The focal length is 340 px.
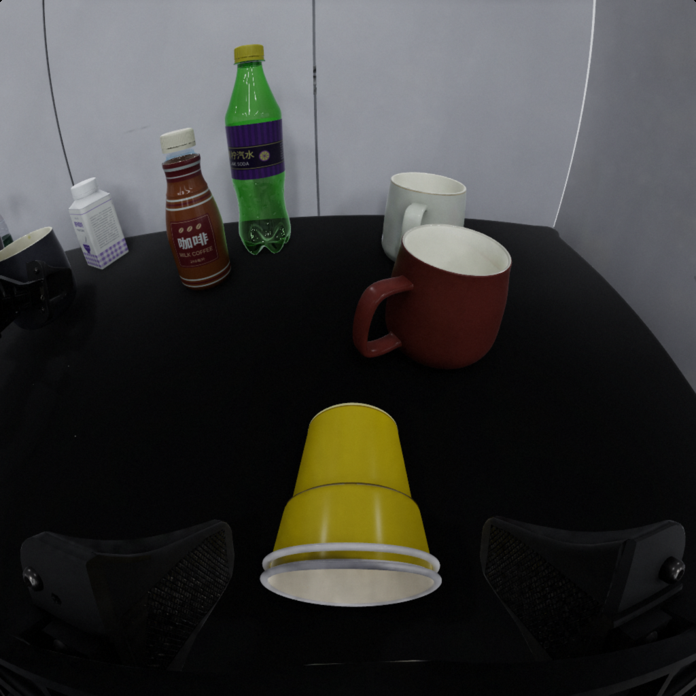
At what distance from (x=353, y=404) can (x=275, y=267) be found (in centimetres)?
24.3

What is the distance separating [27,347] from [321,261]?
373mm

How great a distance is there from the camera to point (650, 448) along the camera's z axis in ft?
0.621

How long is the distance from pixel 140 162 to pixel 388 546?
54.9 centimetres

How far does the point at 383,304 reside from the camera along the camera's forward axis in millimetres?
314

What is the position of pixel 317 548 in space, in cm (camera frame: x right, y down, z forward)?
(-1.0, 6.7, 9.9)

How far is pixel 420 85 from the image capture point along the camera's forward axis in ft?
1.137

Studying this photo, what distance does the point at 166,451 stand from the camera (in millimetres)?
198

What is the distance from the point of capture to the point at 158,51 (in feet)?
0.900

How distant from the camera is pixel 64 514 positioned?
153mm

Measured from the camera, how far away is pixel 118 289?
1.125ft

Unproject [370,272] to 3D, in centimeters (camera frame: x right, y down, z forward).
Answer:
(2.4, -8.0, 35.6)

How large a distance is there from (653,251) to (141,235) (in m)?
0.750

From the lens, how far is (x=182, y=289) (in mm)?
336

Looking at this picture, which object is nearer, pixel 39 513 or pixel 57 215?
pixel 39 513

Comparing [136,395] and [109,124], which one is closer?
[136,395]

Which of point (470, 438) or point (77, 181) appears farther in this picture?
point (77, 181)
